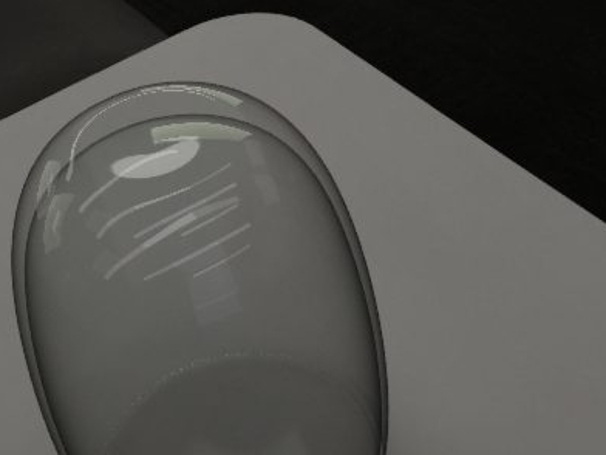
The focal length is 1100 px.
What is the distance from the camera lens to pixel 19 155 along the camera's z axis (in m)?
0.43

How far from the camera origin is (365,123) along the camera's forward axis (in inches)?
16.44

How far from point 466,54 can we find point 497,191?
1182mm

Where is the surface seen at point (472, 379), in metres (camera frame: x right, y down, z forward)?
(0.048, 0.043, 0.323)

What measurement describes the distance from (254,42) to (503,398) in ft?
0.69

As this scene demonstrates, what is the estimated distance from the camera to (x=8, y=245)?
1.281 ft

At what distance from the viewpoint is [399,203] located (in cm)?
38.2

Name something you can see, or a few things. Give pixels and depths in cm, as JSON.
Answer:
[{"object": "clear glass", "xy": [241, 277], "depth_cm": 21.9}]

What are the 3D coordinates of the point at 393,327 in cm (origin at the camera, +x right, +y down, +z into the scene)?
(2.7, 3.0, 34.1)

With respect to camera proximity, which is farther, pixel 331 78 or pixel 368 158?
pixel 331 78

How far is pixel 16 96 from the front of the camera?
79.5 cm

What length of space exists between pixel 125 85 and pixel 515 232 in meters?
0.18

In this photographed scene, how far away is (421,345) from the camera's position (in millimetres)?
335

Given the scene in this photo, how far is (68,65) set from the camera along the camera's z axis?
0.82 metres

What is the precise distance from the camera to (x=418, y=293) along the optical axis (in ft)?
1.15

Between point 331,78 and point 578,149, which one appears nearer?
point 331,78

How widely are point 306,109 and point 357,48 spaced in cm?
116.8
